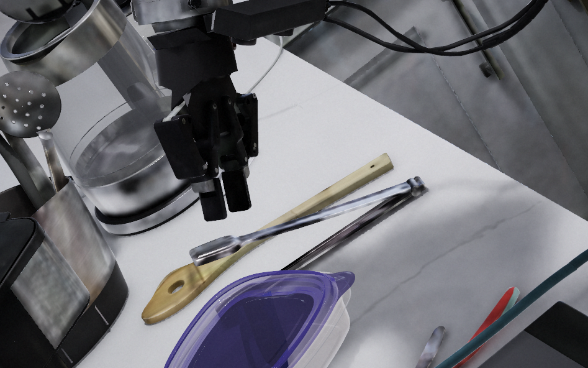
(1) Which one is closer to the lens, the steel skimmer at (36, 98) or the teal cable at (557, 275), in this image?
Solution: The teal cable.
(2) Compute the depth of the purple lid at (271, 312) in camera coordinates. I need it in cm.
Solution: 214 cm.
(3) Measure the purple lid at (271, 312) to the teal cable at (557, 275), straight line. I need it in cm.
Solution: 30 cm.
